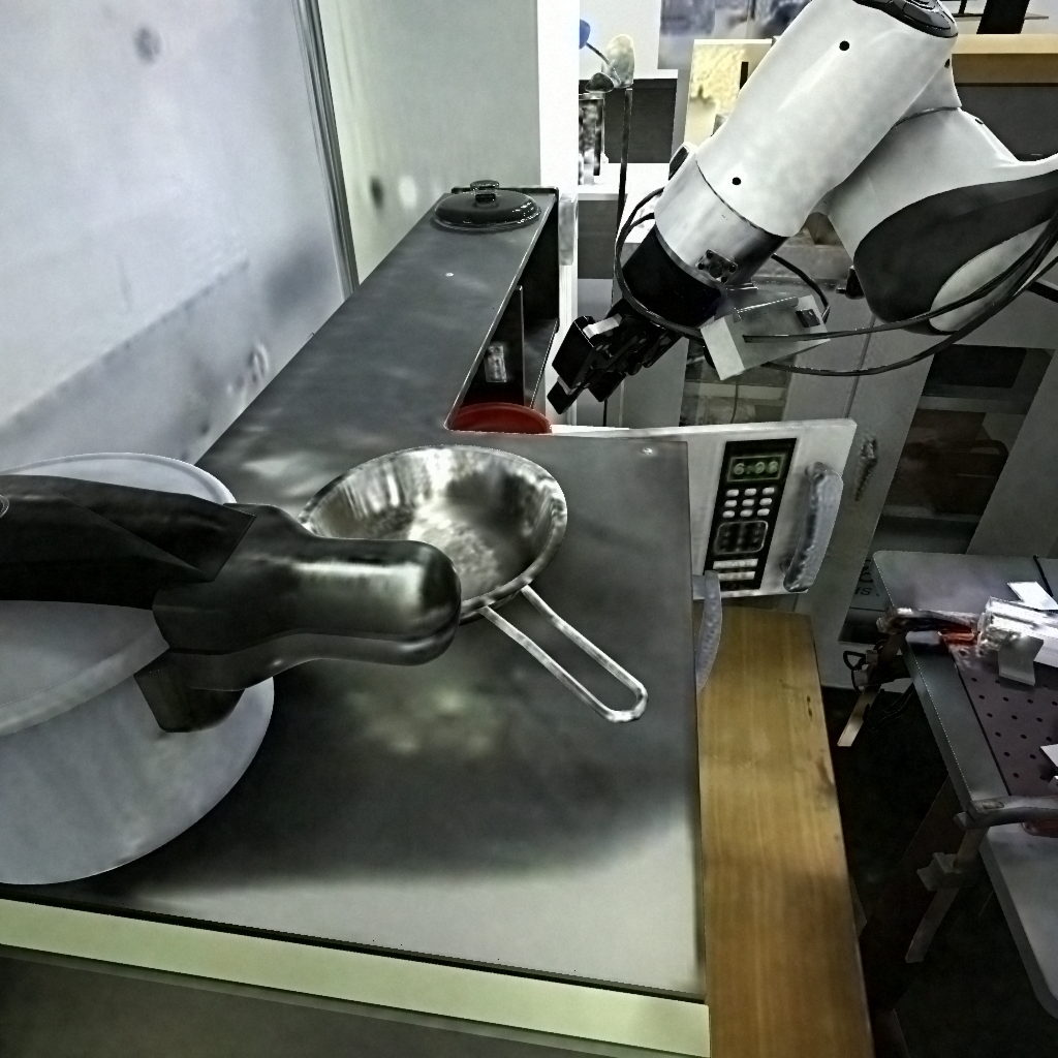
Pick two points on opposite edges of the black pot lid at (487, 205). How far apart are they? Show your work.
Actual span ≈ 11.3 cm
Edge pixels: (437, 205), (538, 205)
Span in the image = 538 - 437 = 101 px
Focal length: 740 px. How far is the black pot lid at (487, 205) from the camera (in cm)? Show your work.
Distance = focal length × actual span / span in the image = 740 × 11.3 / 101 = 82.8 cm
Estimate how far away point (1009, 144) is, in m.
1.119
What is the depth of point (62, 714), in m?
0.194
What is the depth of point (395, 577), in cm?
20.1
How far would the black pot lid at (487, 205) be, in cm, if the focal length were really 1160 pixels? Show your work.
Distance = focal length × actual span / span in the image = 1160 × 11.3 / 101 = 129.8 cm
